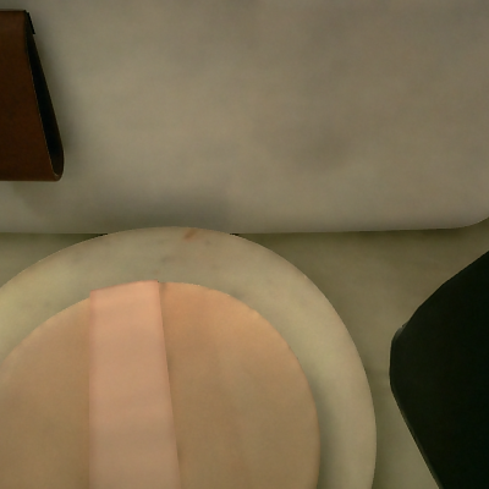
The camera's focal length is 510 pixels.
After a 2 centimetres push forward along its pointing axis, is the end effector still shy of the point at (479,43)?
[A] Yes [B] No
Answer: A
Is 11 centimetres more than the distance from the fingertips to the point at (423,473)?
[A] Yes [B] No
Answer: A
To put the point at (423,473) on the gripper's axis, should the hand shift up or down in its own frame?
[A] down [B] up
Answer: A
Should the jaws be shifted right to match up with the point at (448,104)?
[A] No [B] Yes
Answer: B
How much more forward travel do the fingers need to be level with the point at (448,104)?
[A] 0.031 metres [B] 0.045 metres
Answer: B
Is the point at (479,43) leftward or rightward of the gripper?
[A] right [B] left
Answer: A
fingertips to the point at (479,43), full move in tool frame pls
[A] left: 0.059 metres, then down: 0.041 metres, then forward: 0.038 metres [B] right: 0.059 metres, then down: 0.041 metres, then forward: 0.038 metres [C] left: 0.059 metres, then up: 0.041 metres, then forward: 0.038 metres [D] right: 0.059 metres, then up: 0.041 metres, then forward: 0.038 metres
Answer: D
